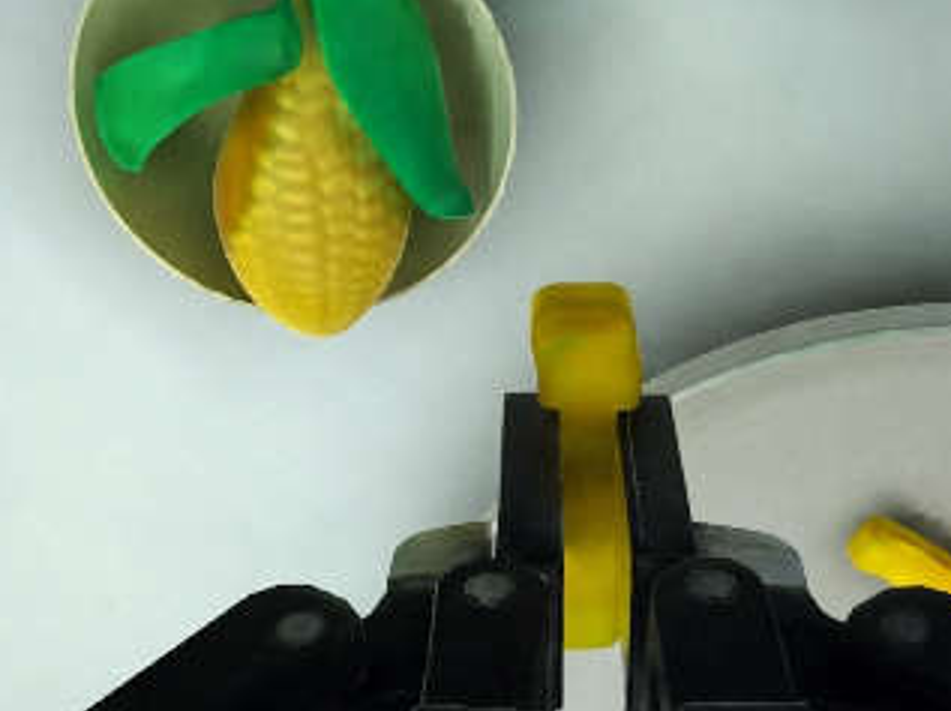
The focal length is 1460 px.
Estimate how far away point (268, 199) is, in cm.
25.5
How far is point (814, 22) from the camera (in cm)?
29.8
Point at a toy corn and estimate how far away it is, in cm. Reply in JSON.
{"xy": [331, 142], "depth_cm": 25.5}
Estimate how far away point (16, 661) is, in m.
0.379
